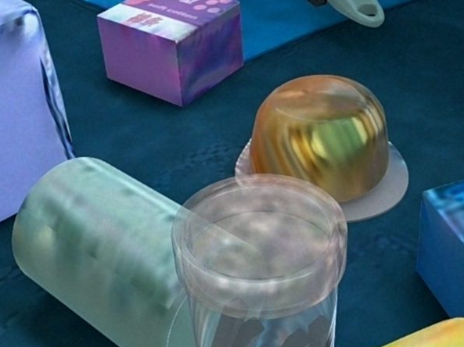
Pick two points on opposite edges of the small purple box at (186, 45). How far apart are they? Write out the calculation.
Actual size ≈ 9.2 cm
Edge pixels: (102, 51), (242, 42)
Apparent size = √((242 − 102)² + (51 − 42)²) = 140 px
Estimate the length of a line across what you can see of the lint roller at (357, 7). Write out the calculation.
Actual size ≈ 3.2 cm
Edge pixels: (333, 7), (381, 7)
Apparent size = 381 − 333 = 48 px
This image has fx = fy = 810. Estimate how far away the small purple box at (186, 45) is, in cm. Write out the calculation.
Depth = focal length × actual size / apparent size = 810 × 9.2 / 140 = 53.2 cm
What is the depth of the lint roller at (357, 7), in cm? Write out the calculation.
Depth = focal length × actual size / apparent size = 810 × 3.2 / 48 = 54.0 cm
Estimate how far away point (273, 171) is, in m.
0.419
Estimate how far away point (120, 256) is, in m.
0.320
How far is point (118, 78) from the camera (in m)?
0.541
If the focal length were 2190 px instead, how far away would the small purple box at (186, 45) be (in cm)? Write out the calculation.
Depth = focal length × actual size / apparent size = 2190 × 9.2 / 140 = 143.9 cm
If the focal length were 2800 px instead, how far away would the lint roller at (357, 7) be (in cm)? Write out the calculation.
Depth = focal length × actual size / apparent size = 2800 × 3.2 / 48 = 186.7 cm
